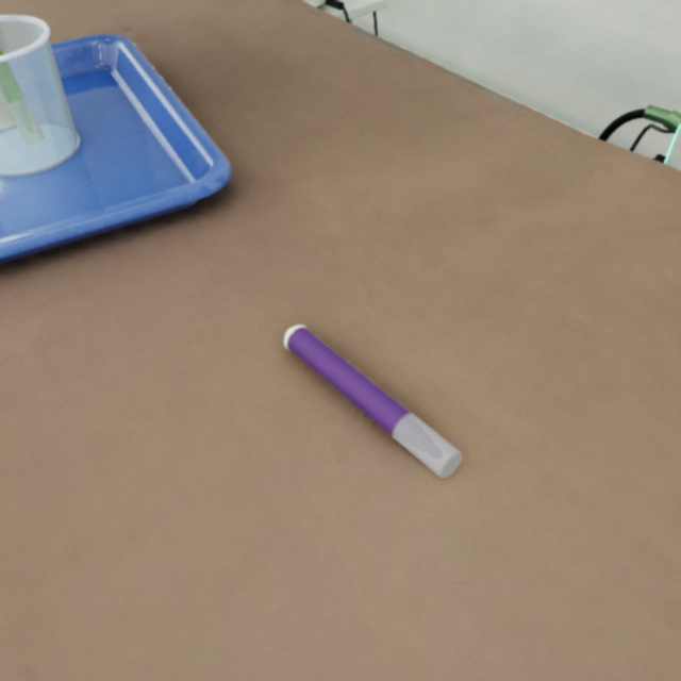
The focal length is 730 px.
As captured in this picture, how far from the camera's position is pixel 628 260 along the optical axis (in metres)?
0.486

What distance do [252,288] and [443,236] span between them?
0.459 feet

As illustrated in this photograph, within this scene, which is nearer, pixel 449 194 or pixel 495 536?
pixel 495 536

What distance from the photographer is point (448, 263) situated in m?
0.490

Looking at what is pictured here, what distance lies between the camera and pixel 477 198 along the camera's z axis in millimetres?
545

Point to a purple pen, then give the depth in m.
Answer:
(319, 362), 0.407 m

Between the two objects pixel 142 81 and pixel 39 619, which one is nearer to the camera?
pixel 39 619

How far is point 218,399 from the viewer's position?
409mm

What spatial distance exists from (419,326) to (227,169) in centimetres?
19.5

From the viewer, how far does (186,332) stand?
1.475 feet

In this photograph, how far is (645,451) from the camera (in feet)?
1.227

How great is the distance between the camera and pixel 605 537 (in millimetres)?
340

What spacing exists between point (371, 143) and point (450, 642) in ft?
1.380

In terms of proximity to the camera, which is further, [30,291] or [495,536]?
[30,291]

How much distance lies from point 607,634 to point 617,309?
213 millimetres

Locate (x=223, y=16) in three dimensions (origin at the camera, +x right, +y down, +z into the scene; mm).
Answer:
(-132, -367, 823)

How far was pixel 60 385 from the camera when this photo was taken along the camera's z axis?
1.380 feet

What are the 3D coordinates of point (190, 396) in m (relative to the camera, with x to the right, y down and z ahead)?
(-0.085, 0.032, 0.411)

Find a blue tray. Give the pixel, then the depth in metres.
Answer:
[108, 180], 0.572 metres
